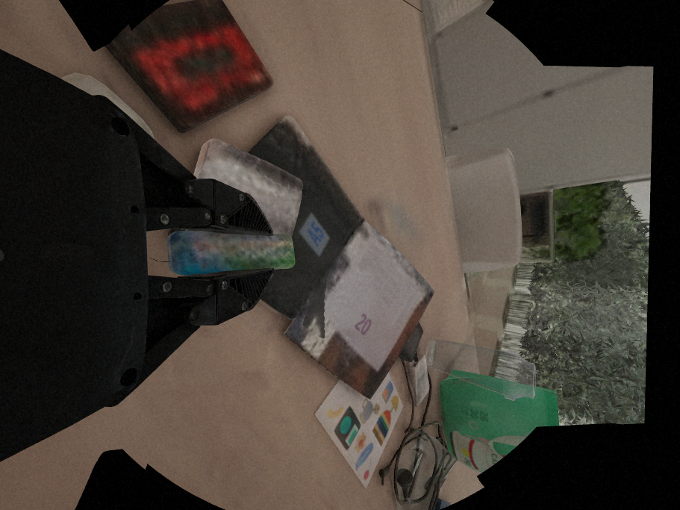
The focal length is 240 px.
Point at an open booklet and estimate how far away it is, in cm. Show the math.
Pixel: (375, 285)
Edges: (325, 368), (404, 257)
Span in the image = √((404 − 325)² + (368 − 257)²) = 136 px
Real span ≈ 22.9 cm
Distance from the camera = focal length × real span ÷ span in the image = 240 × 22.9 ÷ 136 = 40.4 cm
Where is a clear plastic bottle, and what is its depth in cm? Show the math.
Pixel: (460, 365)
Edges: (463, 380), (470, 345)
Span in the image = √((470 − 463)² + (380 − 345)²) = 36 px
Real span ≈ 8.0 cm
Distance from the camera = focal length × real span ÷ span in the image = 240 × 8.0 ÷ 36 = 53.3 cm
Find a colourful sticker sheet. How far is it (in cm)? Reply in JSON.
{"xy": [347, 419], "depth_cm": 37.1}
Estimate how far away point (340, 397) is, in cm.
35.8
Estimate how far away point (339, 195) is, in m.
0.345
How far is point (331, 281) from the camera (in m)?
0.333
